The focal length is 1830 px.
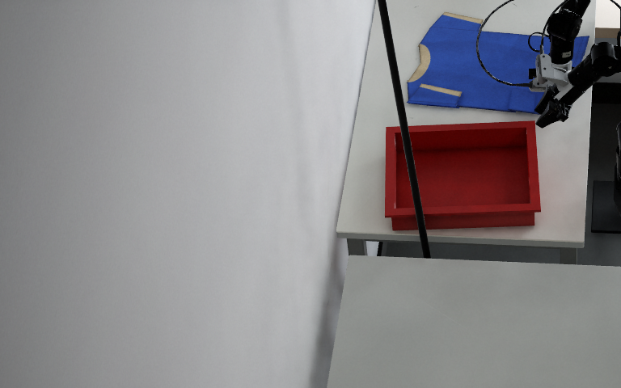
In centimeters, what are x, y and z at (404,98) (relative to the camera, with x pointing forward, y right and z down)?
(465.3, 24.0, -24.4)

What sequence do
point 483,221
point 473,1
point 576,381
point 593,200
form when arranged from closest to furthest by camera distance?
1. point 576,381
2. point 483,221
3. point 473,1
4. point 593,200

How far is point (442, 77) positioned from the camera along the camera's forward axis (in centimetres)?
468.5

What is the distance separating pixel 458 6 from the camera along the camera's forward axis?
4.87 meters

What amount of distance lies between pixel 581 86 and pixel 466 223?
432 millimetres

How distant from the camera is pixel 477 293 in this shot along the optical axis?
4.18 meters

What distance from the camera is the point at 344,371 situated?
405.9 centimetres

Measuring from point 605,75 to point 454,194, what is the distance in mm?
497

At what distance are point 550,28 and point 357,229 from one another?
67.0cm

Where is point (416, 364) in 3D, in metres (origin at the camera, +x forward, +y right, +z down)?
(4.054, 0.234, 0.377)

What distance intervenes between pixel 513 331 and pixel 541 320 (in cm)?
6.9

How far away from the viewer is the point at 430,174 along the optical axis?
4.46 metres

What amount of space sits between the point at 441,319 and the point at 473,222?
0.29 m

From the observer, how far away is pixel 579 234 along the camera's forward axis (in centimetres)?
428.3

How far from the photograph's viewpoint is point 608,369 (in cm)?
399.5

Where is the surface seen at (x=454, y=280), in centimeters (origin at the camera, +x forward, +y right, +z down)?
(421.0, 33.1, 19.8)

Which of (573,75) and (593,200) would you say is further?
(593,200)

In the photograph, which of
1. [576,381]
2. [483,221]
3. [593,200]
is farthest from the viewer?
[593,200]

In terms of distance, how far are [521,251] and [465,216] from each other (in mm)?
995

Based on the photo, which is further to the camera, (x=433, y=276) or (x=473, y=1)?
(x=473, y=1)

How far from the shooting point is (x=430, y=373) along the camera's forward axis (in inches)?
158.73

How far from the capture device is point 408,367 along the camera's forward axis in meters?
4.05

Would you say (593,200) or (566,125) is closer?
(566,125)
